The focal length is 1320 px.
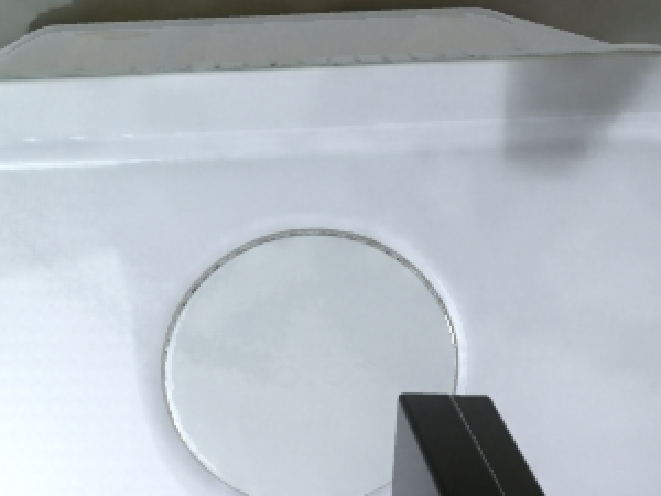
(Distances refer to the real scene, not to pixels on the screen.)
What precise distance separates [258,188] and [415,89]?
0.098 ft

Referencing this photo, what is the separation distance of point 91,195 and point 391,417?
0.210ft

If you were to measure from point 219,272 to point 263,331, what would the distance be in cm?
1.3

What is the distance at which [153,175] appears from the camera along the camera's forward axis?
0.703 ft

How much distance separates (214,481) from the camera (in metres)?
0.231

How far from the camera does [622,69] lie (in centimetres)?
21.4

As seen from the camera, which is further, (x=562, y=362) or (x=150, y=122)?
(x=562, y=362)

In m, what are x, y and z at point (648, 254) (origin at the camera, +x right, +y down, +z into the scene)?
(0.053, 0.001, 0.226)

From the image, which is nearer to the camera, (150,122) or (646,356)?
(150,122)

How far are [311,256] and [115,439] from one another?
4.7cm

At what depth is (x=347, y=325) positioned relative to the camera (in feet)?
0.733

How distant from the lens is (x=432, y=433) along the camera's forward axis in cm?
15.3

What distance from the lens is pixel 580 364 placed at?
0.230 m

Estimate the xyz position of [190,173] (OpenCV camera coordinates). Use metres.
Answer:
(-0.023, -0.012, 0.215)

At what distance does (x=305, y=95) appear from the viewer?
0.691 ft

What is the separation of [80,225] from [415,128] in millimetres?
57

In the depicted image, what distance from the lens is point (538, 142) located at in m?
0.219

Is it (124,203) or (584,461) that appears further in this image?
(584,461)

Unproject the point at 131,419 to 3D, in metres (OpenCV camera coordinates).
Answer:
(-0.034, 0.030, 0.226)

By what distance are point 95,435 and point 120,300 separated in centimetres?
2.5

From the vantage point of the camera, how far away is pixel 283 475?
0.230m
